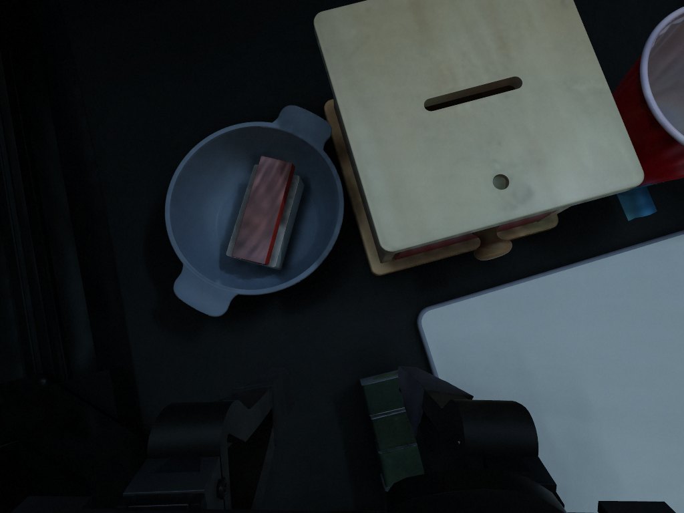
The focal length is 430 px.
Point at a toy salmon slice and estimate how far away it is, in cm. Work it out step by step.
Location: (268, 220)
Edge pixels: (249, 261), (277, 159)
Span in pixels = sqrt((277 - 249)**2 + (261 - 159)**2) = 106 px
Actual span ~ 7.5 cm
Depth = focal length * actual span / span in pixels = 430 * 7.5 / 106 = 30.4 cm
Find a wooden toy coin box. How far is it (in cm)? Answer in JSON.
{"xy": [411, 85], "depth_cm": 24.3}
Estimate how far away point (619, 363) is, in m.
0.31
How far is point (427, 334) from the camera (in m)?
0.32
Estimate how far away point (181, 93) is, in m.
0.36
